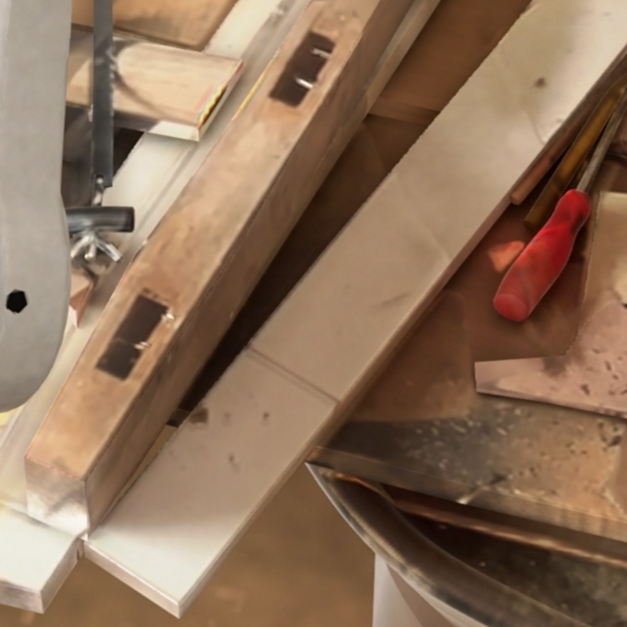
what depth is the mortised wooden post at (175,290) at
Round it. Reply in plain English.

Roughly 4 ft.

Estimate the camera's range to the thin yellow-brown stick at (553,197). Round it. Reply in plain English.

Close to 5 ft.

I want to know how far the thin reddish-brown stick at (549,153) is from the camera. Round it. Reply in plain English.

Maybe 5 ft.

Depth reading at the long whitish board at (473,146)? Round it. Reply in plain English.

5 ft, roughly.

How far from the camera would you say the hacksaw at (85,222) is? Round it. Reply in plain English.

Approximately 4 ft.

Is the pale wooden block at (153,83) nearer than 8 ft to the camera or not?

Yes

Work out how far the point at (402,540) is from the camera's viewpoint. Round it. Reply in plain English.

Close to 4 ft.

